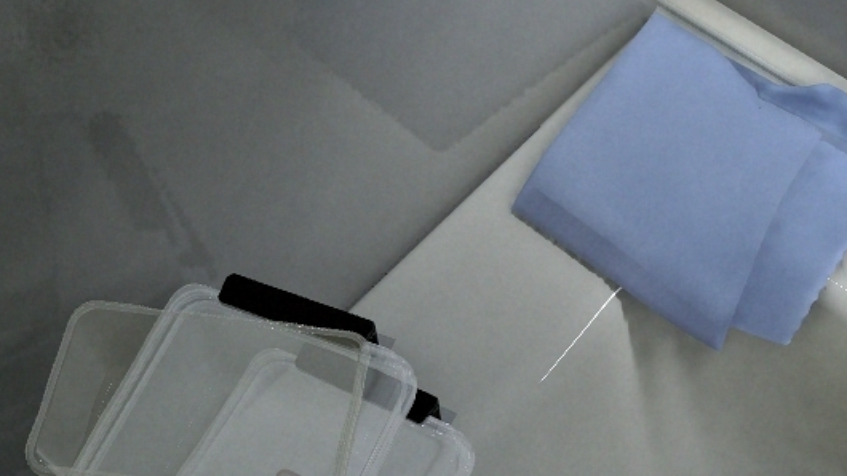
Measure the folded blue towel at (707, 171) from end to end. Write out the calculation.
Real span ≈ 17.0 cm
Endpoints: (590, 92), (838, 261)
Span in the image = √((838 − 590)² + (261 − 92)²) = 300 px
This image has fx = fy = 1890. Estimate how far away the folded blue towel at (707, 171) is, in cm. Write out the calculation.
Distance = focal length × real span ÷ span in the image = 1890 × 17.0 ÷ 300 = 107.1 cm
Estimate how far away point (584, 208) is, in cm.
102.8
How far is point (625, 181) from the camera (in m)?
1.031
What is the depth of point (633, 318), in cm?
102.3
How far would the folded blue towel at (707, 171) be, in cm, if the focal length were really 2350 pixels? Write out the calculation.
Distance = focal length × real span ÷ span in the image = 2350 × 17.0 ÷ 300 = 133.2 cm
